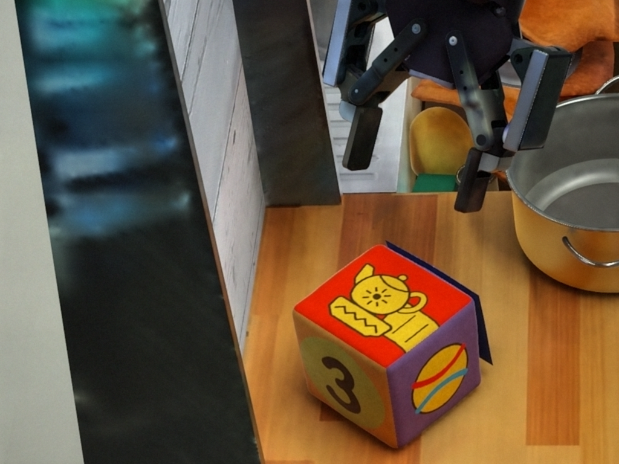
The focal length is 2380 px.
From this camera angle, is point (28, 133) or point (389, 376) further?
point (28, 133)

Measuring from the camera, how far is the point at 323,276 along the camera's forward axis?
1482mm

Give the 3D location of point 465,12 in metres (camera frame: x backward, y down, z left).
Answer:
(-1.335, -0.123, -0.087)

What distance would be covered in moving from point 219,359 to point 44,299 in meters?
1.214

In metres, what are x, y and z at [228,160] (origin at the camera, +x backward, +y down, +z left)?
(-1.401, -0.042, 0.048)

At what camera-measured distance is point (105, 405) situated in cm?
118.2

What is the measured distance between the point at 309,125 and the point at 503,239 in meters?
0.141

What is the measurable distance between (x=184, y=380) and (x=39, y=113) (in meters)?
0.175

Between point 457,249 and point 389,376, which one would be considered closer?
point 389,376

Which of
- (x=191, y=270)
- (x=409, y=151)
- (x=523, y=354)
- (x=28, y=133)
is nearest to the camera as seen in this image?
(x=191, y=270)

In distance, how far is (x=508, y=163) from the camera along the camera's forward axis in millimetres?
1344

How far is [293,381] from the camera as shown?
141.5cm

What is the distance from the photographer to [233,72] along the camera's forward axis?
1.428 m

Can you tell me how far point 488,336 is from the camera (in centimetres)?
142.8

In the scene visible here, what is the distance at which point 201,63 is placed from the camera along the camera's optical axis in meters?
1.323

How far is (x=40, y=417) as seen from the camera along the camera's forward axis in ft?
7.308

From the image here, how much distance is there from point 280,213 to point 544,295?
187 mm
